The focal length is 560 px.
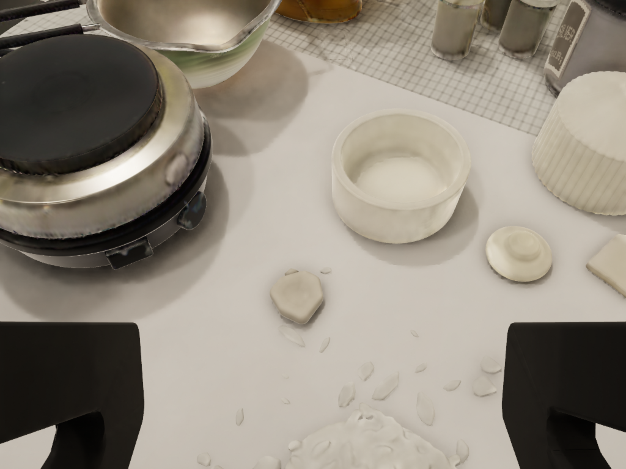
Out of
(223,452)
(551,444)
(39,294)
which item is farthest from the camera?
(39,294)

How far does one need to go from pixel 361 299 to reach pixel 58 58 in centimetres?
20.5

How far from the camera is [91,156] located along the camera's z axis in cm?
25.8

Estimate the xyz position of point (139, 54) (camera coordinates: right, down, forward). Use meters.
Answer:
(-0.092, -0.096, 0.298)

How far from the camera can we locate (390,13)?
1.492 feet

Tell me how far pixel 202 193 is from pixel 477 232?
158 millimetres

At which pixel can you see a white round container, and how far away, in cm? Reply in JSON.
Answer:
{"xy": [412, 165], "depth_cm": 34.6}

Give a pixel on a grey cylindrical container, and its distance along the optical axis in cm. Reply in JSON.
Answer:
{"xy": [458, 31], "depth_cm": 39.7}

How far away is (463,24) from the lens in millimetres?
393

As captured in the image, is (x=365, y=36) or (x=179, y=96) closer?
(x=179, y=96)

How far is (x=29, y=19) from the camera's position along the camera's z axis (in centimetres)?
45.1

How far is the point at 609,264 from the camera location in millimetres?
305

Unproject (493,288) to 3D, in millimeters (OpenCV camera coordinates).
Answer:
(97, 29, 303)

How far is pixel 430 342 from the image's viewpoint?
284 mm

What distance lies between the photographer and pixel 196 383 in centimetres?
27.2

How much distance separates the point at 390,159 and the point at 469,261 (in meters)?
0.08

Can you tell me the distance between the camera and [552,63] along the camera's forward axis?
388mm

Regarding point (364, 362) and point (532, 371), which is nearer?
point (532, 371)

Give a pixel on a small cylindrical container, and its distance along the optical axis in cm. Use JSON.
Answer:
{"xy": [535, 16], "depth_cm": 38.8}

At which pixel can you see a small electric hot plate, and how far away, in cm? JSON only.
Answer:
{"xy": [95, 194], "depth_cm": 25.7}

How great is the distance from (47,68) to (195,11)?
0.521ft
